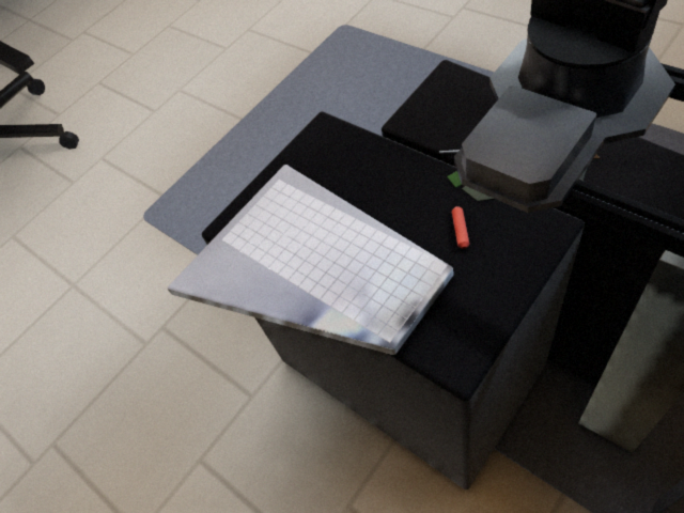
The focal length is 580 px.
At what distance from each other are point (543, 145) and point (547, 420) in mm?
814

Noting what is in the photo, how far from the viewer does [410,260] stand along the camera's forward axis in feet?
2.588

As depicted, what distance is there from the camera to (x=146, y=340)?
1420mm

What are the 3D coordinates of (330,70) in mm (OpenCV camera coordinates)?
(-36, -592, 1853)

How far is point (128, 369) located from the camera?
54.49 inches

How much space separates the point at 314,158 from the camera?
953 millimetres

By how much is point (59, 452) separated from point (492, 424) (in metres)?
0.953

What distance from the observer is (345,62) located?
1860 millimetres

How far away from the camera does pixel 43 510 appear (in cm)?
123.1

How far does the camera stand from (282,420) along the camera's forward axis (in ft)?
4.091

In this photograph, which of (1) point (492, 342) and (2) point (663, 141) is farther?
(2) point (663, 141)

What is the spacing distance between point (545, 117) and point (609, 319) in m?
0.569

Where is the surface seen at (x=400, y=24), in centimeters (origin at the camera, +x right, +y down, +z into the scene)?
(19.2, -76.7, 192.6)

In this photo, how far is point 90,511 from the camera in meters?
1.212

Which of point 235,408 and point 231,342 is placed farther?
point 231,342

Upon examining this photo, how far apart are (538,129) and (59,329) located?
1.358m

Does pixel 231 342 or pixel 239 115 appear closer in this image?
pixel 231 342
